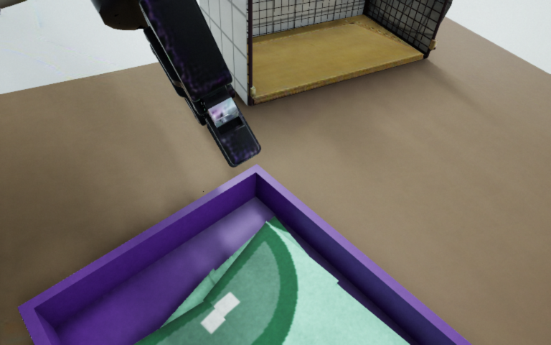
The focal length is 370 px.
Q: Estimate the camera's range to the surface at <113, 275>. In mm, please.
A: 291
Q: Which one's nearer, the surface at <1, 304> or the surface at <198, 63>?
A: surface at <198, 63>
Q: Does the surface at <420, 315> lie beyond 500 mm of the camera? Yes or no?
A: No.
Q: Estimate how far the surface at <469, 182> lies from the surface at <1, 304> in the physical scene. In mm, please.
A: 451
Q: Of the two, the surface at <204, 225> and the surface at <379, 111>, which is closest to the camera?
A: surface at <204, 225>
